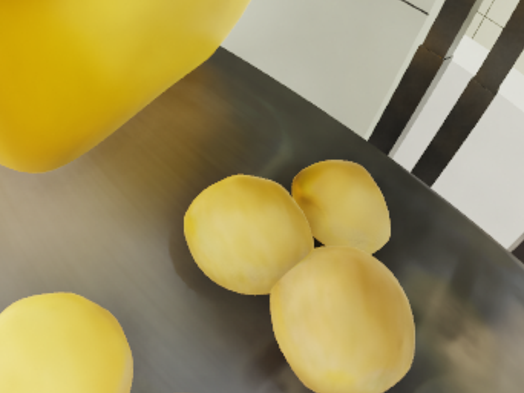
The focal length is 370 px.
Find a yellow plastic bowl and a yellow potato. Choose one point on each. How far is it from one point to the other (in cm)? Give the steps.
Yellow plastic bowl: at (51, 37), depth ~ 7.2 cm
Yellow potato: at (337, 320), depth ~ 9.5 cm
Gap across the image ~ 10.4 cm
Depth gap = 9.5 - 7.2 = 2.3 cm
Distance = sqrt(gap across the image**2 + depth gap**2) = sqrt(10.4**2 + 2.3**2) = 10.7 cm
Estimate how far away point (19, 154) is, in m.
0.101
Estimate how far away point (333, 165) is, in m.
0.147
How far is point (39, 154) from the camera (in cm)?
10.4
